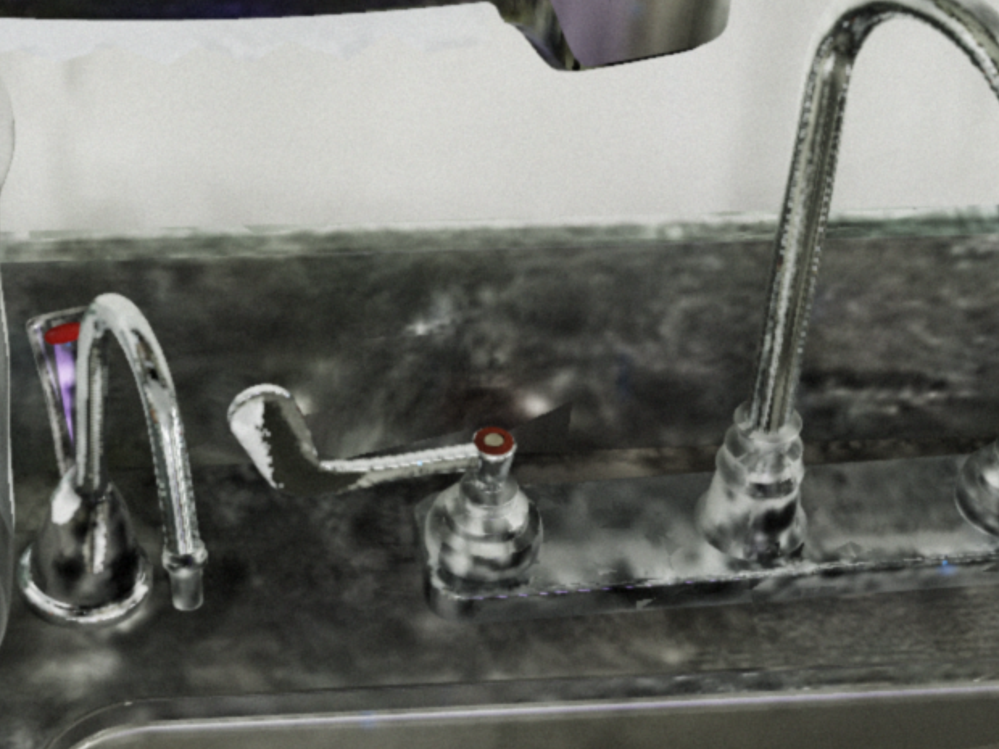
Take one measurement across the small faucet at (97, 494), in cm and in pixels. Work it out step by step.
Real span ≈ 11.8 cm
Opposite edges: (62, 311), (122, 623)
Span in pixels = √((122 - 62)² + (623 - 311)²) = 318 px
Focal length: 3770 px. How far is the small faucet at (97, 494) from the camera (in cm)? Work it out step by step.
Depth = focal length · real span / span in pixels = 3770 · 11.8 / 318 = 139.9 cm
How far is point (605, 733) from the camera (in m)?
1.36
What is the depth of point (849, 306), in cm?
140.5
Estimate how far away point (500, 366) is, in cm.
139.9
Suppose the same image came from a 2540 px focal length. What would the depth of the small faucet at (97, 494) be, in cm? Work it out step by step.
Depth = focal length · real span / span in pixels = 2540 · 11.8 / 318 = 94.3 cm
